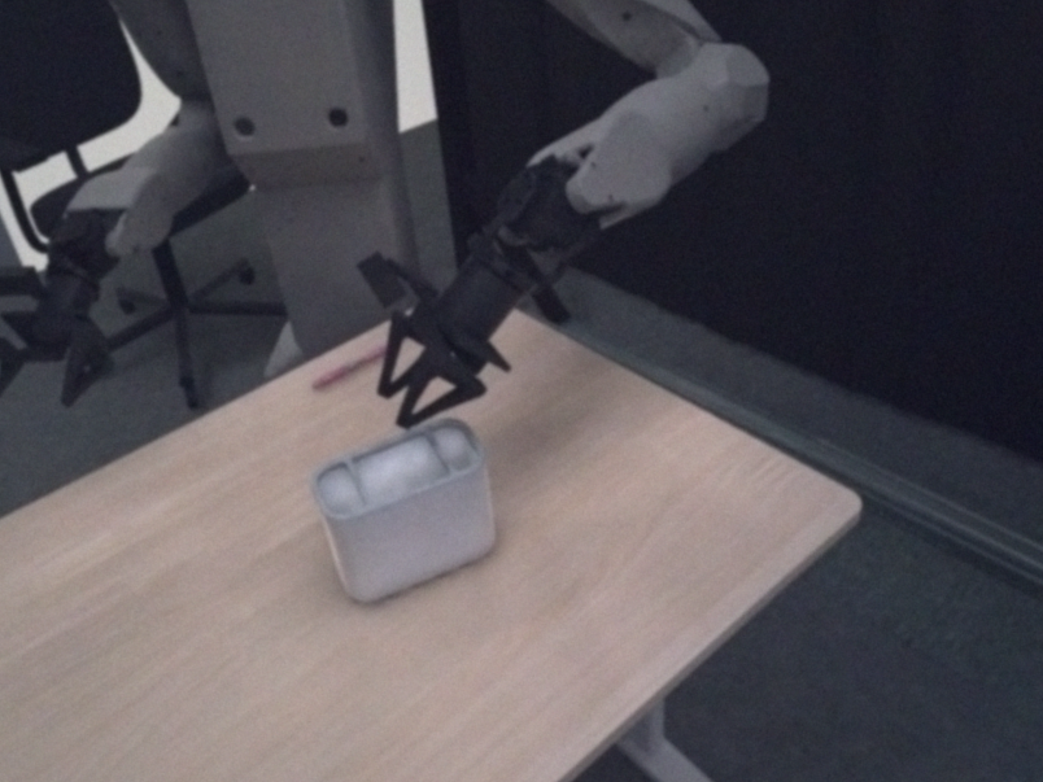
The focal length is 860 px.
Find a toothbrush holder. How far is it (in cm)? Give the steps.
Location: (391, 520)
Opposite edges: (329, 539), (487, 478)
Apparent size = √((487 − 329)² + (539 − 478)²) = 169 px
True size ≈ 14.5 cm
Distance = focal length × true size / apparent size = 860 × 14.5 / 169 = 73.8 cm
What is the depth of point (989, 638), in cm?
132.0
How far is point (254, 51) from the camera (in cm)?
100.8
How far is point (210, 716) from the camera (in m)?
0.696
